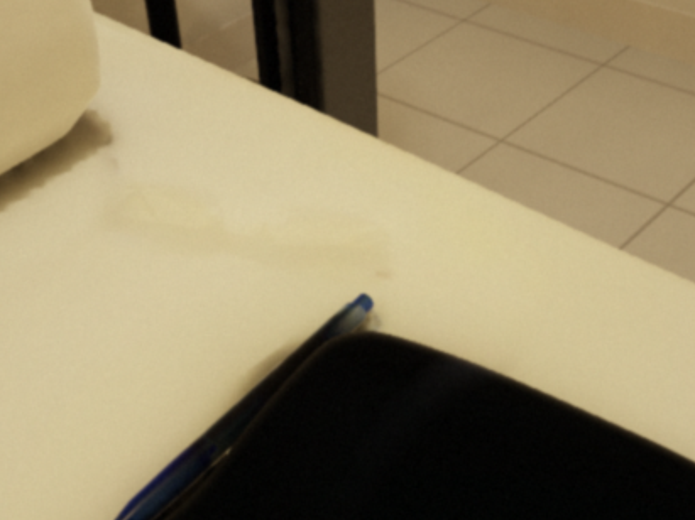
how far away is point [311, 189] from the camera in this shot
(Unit: centimeters) Just the number. 56.6
Is the distance from the camera to point [609, 22] smaller than the distance from the camera to point [26, 81]? Answer yes or no. No.
Compare the depth of point [355, 455] and point [565, 95]. Which is farther? point [565, 95]
Which sits further from the lens, point [246, 323] or point [168, 120]? point [168, 120]
I need the actual distance from point [246, 323] to point [311, 189], not the on-screen one. (Unit: centimeters) Just the number. 10.2
how far between point [609, 22] and point [565, 95]
(Unit: centimeters) Just the number. 25.5
